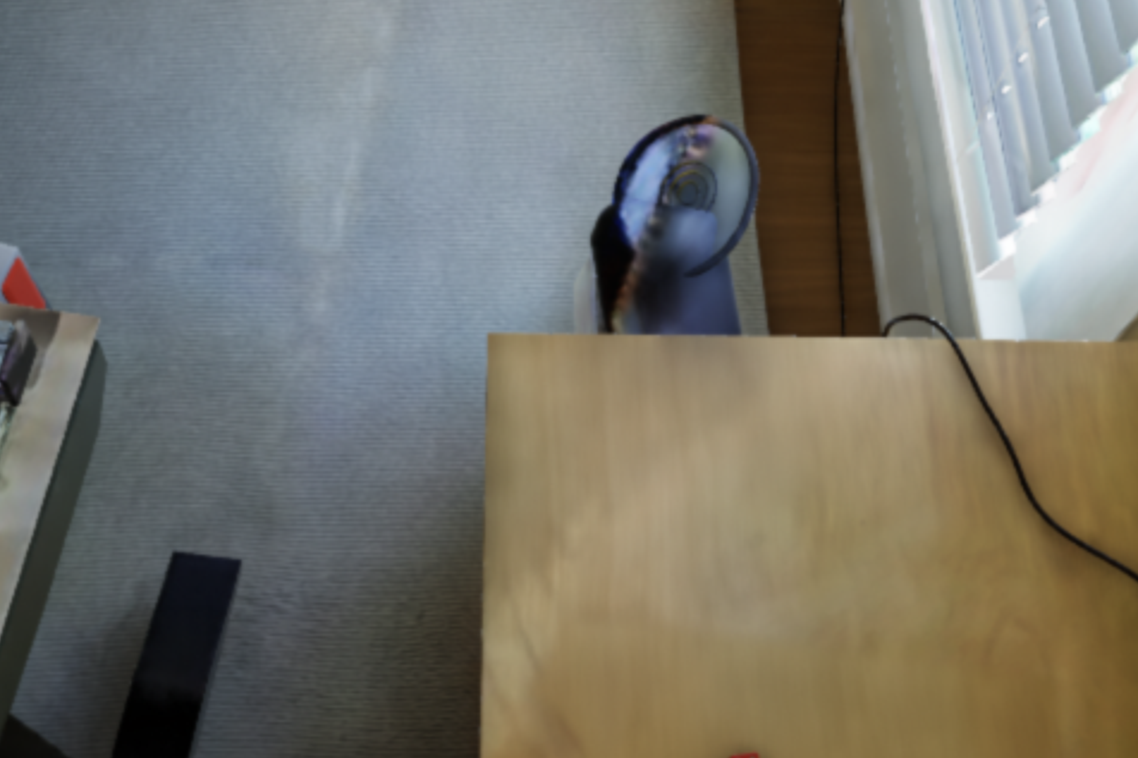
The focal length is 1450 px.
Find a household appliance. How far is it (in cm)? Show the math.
Location: (639, 249)
Opposite edges: (597, 218), (742, 236)
Span in pixels = sqrt((742 - 597)**2 + (236 - 218)**2) = 146 px
True span ~ 15.0 cm
Distance from the camera = focal length * true span / span in pixels = 1450 * 15.0 / 146 = 149.0 cm
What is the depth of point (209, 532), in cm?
157.6
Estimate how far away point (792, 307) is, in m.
1.772
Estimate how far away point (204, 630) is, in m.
1.408
